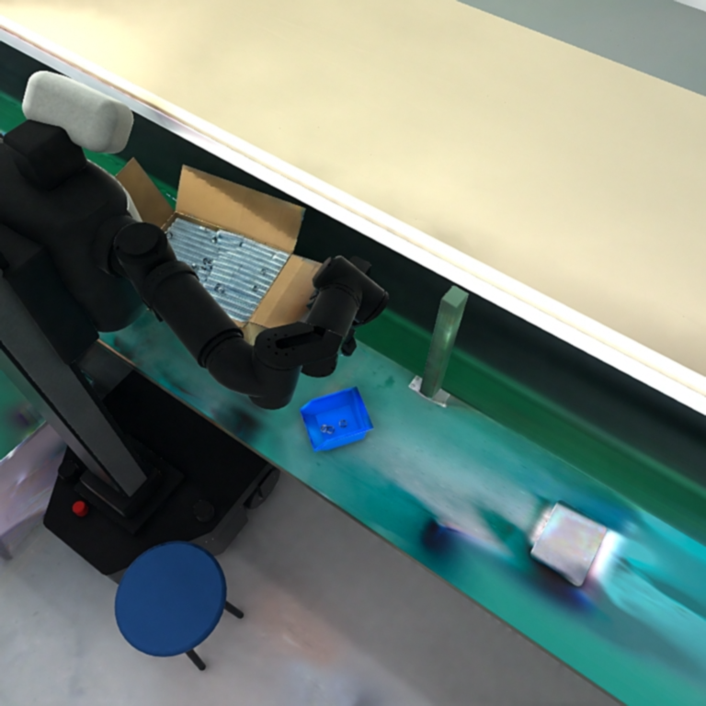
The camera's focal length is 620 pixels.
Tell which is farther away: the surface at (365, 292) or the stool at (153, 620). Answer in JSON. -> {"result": "stool at (153, 620)"}
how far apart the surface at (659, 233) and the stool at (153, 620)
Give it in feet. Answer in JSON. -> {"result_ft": 4.8}
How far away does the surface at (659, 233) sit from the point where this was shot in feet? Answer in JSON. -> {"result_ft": 4.1}
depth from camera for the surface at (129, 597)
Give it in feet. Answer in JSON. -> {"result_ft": 5.2}
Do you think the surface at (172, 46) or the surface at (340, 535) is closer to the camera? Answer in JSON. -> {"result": "surface at (172, 46)"}
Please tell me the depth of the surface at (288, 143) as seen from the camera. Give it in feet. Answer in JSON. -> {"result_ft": 4.5}
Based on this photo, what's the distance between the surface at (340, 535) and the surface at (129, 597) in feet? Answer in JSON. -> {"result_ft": 2.4}
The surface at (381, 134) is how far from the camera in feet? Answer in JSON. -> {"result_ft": 4.6}
